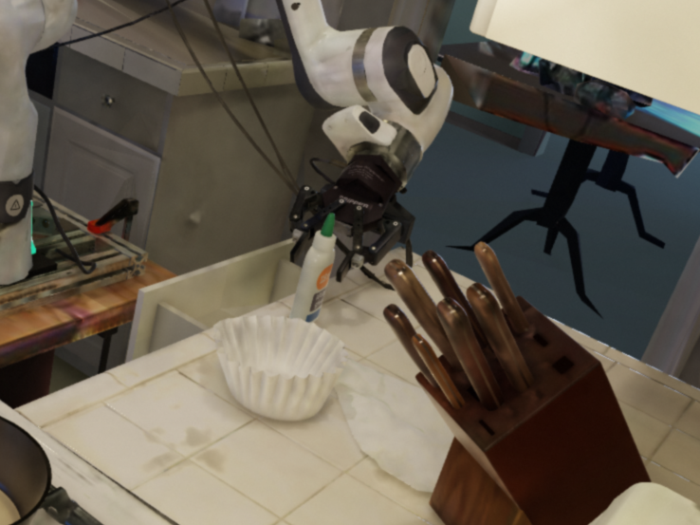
**Question:** Quick one: is the white fluted container near (259, 365) under 0.094 m wide?
**Answer:** no

**Question:** How far into the scene is the white glue bottle, counting from the camera, in m? Digits only.
**Answer:** 1.198

